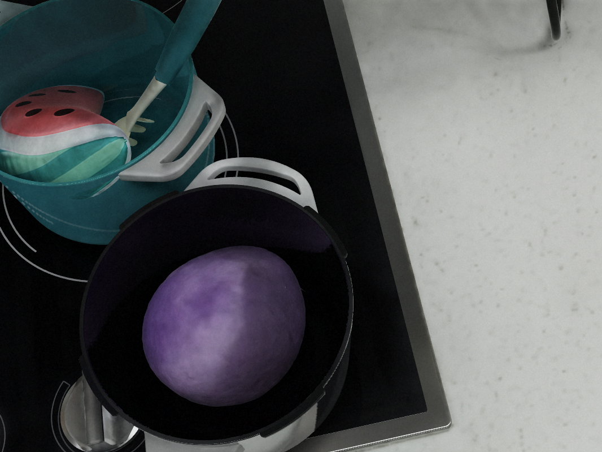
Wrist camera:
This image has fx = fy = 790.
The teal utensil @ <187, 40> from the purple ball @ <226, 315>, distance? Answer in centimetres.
~13.0 cm

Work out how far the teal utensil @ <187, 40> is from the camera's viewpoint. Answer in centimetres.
~36.8 cm

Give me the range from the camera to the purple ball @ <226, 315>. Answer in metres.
~0.340 m

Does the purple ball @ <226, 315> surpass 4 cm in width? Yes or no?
Yes

